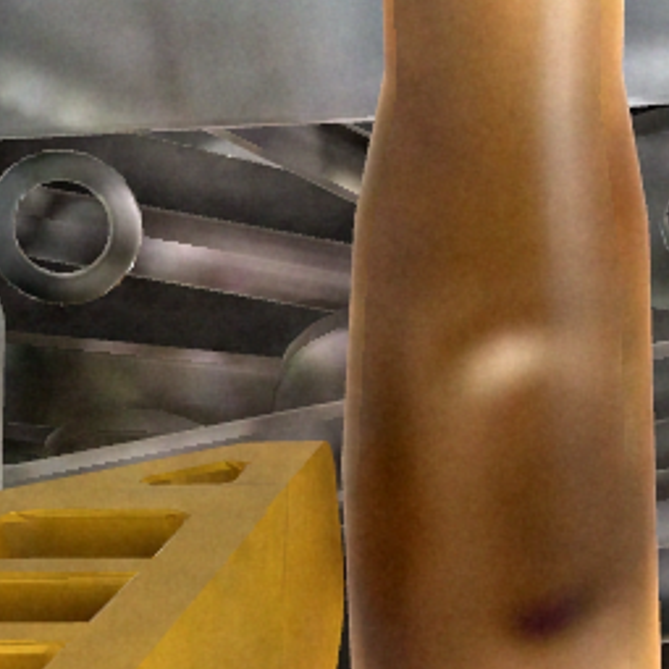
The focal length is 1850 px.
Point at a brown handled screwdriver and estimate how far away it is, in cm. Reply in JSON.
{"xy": [444, 636], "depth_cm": 12.7}
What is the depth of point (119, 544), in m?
0.105
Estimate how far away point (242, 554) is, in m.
0.097
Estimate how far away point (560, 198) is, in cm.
11.2
